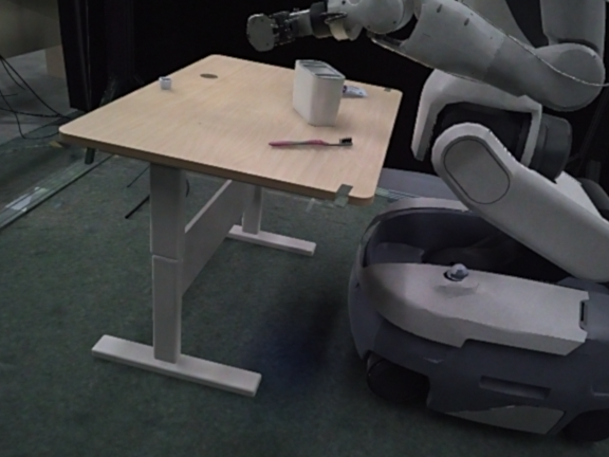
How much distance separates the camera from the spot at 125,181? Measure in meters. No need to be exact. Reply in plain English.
Looks like 2.2 m.
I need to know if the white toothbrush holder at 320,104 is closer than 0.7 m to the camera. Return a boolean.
False
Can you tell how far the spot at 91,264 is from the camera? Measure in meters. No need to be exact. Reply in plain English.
Looks like 1.7 m.
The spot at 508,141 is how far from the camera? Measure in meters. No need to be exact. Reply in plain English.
About 1.1 m.
